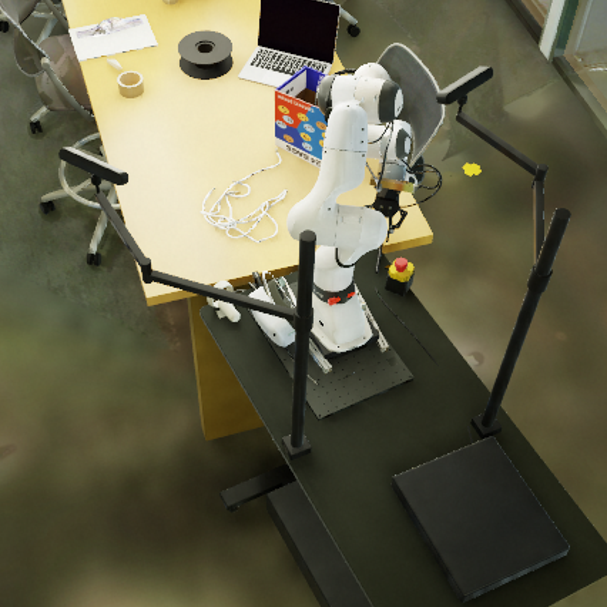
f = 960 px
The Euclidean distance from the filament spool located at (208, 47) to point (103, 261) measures 1.16 m.
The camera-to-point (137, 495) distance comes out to 3.50 m.
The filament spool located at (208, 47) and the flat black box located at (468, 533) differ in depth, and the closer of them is the flat black box.
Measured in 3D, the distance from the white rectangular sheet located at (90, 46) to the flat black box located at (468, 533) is 2.31 m.
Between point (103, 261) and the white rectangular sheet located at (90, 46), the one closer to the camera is the white rectangular sheet located at (90, 46).
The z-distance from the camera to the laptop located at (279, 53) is 3.57 m.
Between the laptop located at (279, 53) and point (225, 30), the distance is 0.25 m.
